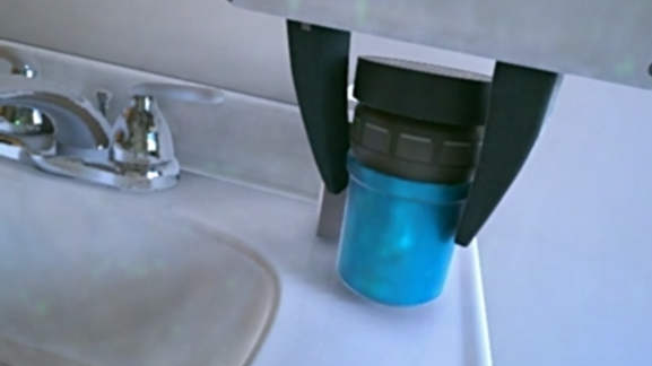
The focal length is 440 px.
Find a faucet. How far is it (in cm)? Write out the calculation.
Pixel: (63, 106)
Endpoints: (72, 178), (96, 108)
Apparent size = √((96 − 72)² + (178 − 108)²) = 74 px
Real size ≈ 5.5 cm
Distance = focal length × real size ÷ apparent size = 440 × 5.5 ÷ 74 = 32.7 cm
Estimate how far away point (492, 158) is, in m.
0.183
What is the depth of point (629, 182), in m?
0.342
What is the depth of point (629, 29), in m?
0.131
